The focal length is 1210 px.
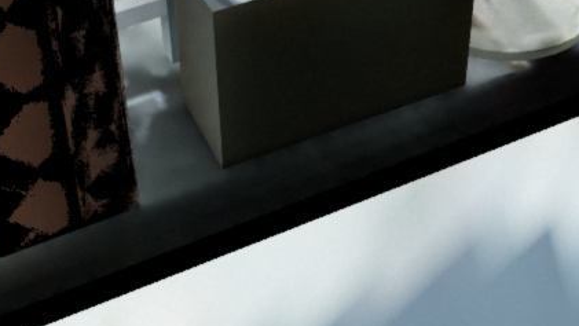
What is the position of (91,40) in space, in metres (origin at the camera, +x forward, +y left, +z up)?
(1.506, 0.249, 0.154)

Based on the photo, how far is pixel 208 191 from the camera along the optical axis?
5.715 feet

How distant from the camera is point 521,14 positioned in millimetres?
1977

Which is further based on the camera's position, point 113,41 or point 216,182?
point 216,182

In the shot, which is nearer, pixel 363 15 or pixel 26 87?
pixel 26 87

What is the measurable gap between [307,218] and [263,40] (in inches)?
10.72

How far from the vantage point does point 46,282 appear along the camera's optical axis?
5.285 feet

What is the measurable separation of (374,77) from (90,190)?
46.4 cm

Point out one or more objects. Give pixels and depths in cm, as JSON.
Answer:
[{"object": "dark rectangular box", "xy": [286, 73], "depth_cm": 172.3}]

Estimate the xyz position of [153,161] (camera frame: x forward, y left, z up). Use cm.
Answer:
(179.3, 20.3, 0.2)

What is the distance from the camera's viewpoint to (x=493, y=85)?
1.920m

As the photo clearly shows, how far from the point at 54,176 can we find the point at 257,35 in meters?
0.337

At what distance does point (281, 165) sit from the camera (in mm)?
1783

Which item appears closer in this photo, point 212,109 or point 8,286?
point 8,286

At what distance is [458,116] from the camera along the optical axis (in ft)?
6.115

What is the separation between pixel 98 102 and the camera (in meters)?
1.570

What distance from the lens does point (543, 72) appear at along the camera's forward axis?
194.5cm

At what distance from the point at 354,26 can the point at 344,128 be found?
18.3 centimetres
